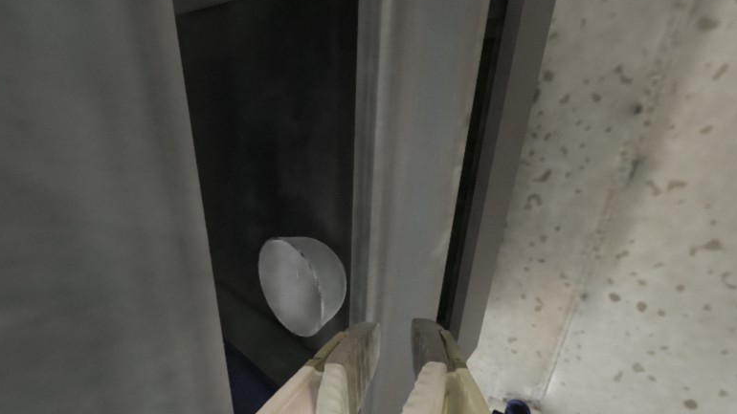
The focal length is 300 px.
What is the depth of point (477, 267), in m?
0.46
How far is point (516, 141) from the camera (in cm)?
44.3
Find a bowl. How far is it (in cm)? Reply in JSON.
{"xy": [298, 276], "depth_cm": 42.3}
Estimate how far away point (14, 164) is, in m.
0.08
